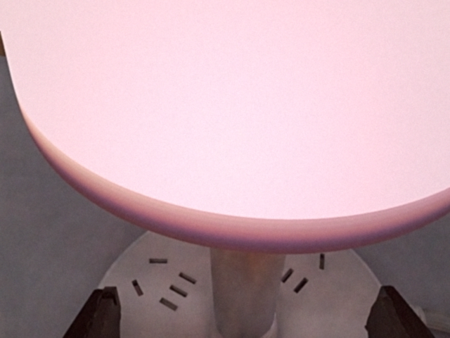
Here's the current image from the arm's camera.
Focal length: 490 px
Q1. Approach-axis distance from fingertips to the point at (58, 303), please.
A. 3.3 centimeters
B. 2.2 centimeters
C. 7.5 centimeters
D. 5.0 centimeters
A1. D

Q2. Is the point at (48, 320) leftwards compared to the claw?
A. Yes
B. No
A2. A

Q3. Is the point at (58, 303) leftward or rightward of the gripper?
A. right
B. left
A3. B

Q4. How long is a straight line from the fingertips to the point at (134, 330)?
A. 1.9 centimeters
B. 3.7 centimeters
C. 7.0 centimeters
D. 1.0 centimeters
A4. C

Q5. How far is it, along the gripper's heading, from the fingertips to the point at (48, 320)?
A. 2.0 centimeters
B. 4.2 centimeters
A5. B

